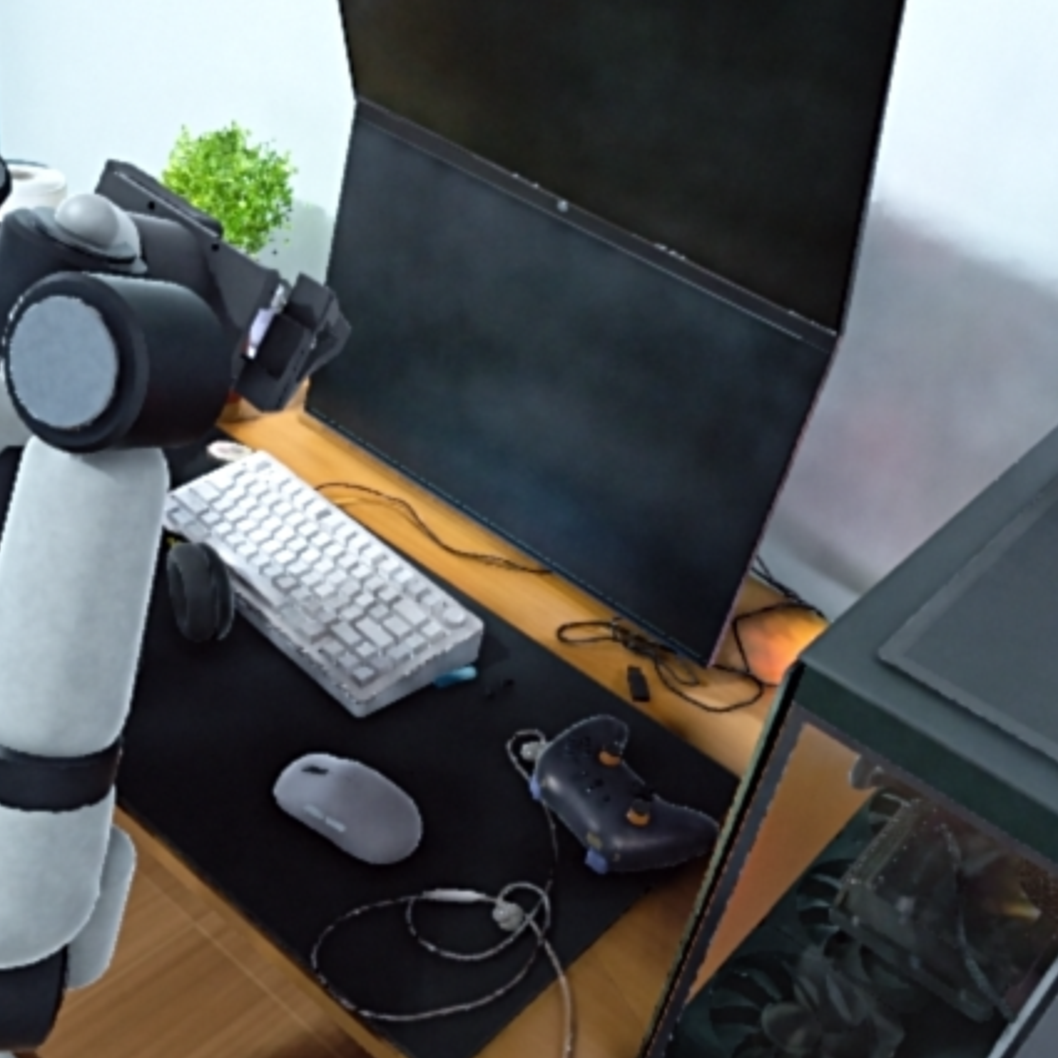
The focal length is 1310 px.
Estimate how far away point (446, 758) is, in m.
1.054
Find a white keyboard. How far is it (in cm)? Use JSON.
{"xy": [387, 626], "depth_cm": 111.4}
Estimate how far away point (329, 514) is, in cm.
122.5
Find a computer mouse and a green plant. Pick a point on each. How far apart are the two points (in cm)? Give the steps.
Computer mouse: pixel (377, 822), depth: about 94.5 cm
Green plant: pixel (205, 170), depth: about 146.6 cm
Gap in the image plane: about 69.7 cm
Depth gap = 146.6 - 94.5 = 52.1 cm
Straight-line distance = sqrt(gap in the image plane^2 + depth gap^2) = sqrt(69.7^2 + 52.1^2) = 87.0 cm
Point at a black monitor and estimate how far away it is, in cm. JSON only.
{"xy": [660, 118], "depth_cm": 98.7}
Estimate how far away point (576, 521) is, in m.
1.217
